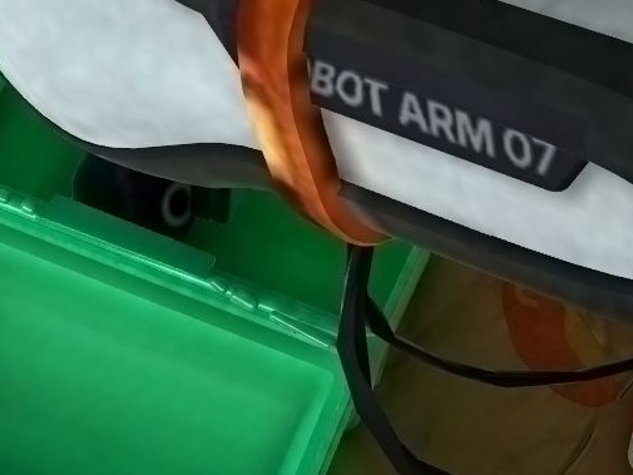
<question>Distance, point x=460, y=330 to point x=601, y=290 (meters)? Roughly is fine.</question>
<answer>About 0.4 metres</answer>
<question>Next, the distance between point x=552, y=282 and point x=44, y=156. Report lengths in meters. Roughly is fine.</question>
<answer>About 0.5 metres</answer>
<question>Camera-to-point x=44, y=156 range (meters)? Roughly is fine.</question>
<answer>About 1.4 metres</answer>
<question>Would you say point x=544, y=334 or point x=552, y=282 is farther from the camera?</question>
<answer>Point x=544, y=334</answer>
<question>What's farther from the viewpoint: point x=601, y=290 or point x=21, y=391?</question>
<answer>Point x=21, y=391</answer>
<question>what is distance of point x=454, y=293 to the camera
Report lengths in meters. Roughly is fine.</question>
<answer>About 1.4 metres</answer>
